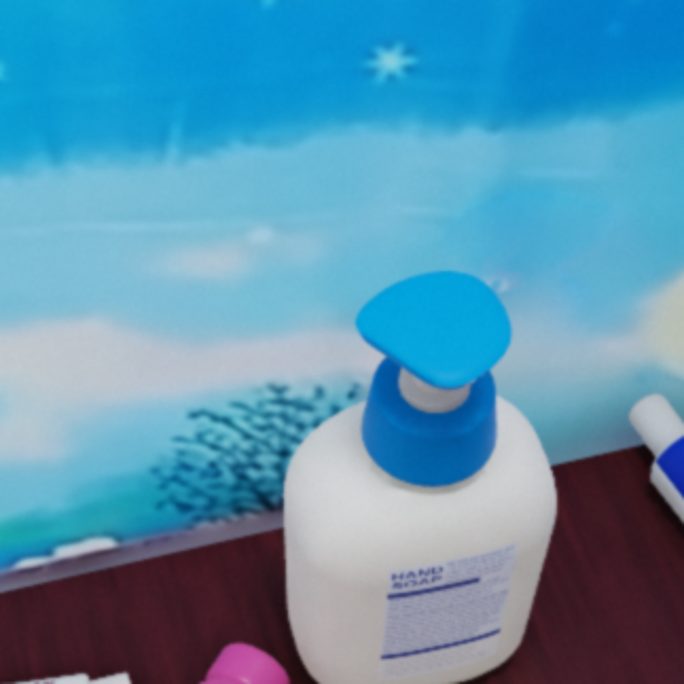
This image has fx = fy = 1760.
### Tell me the distance from the viewpoint to pixel (545, 403). Answer in centimetres. Reply in plain English.
Around 72.0 centimetres.

### The white pump bottle at (380, 602) is how far from the camera, in centimetres? Reply in plain English.
Estimated at 59.0 centimetres.

### Which of the two, pixel (238, 185) or pixel (181, 553), is further from the camera? Reply in plain English.
I'd go with pixel (181, 553).

### Please tell me the depth of pixel (54, 420) as seen from the camera. Answer in centimetres. Reply in plain English.
About 64.2 centimetres from the camera.

### the depth at pixel (630, 32), in centimetres? Reply in plain English.
The depth is 57.9 centimetres.

### Depth estimate for pixel (479, 320), please. Answer in centimetres. Reply in plain English.
52.4 centimetres from the camera.

### Report the point-to-point distance between pixel (181, 553) and the white pump bottle at (380, 602). Answer in centimetres. Reply in plain English.
Roughly 12.8 centimetres in a straight line.

### How far is pixel (54, 420) away from pixel (630, 32), in centimetres? Reply in plain English.
Somewhere around 24.4 centimetres.

